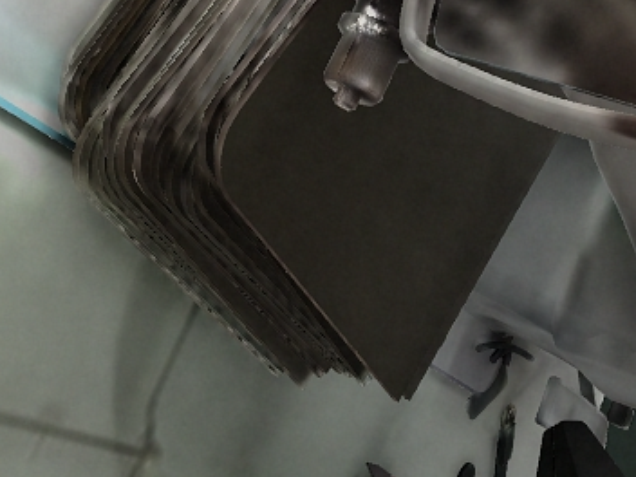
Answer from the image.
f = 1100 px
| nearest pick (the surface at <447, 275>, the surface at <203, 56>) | The surface at <203, 56> |
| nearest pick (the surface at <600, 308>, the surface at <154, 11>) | The surface at <154, 11> |
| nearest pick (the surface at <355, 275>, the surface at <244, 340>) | The surface at <355, 275> |
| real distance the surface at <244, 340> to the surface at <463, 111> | 11cm |
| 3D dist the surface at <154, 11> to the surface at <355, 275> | 9cm |
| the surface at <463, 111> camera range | 32cm |
